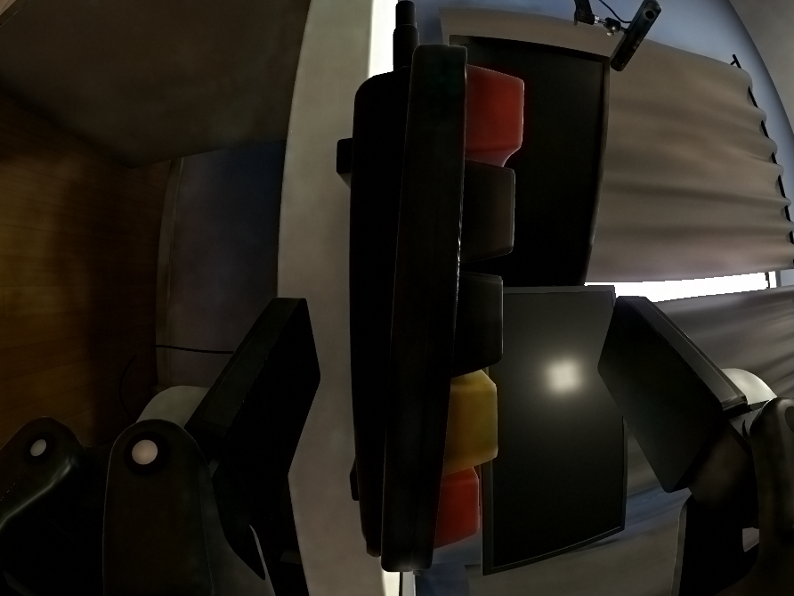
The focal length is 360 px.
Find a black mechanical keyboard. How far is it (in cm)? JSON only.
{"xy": [426, 439], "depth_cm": 5.4}
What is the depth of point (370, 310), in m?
0.061
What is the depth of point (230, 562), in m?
0.023
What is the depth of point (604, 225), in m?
0.878
